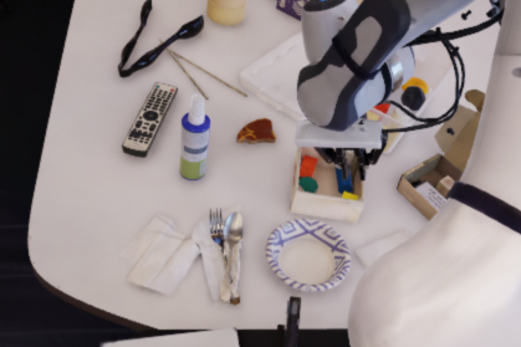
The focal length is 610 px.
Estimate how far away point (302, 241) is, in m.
1.12
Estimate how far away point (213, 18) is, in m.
1.49
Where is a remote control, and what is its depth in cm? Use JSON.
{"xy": [157, 111], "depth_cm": 123.2}
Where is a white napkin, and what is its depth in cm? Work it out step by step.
Position in the image: (159, 263)
Edge pixels: (135, 284), (183, 235)
Size in the image = sqrt((183 - 135)^2 + (284 - 235)^2) = 69 px
Real size: about 12.3 cm
Distance = focal length * real size / size in the image = 610 * 12.3 / 69 = 108.7 cm
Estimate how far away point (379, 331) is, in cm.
39.3
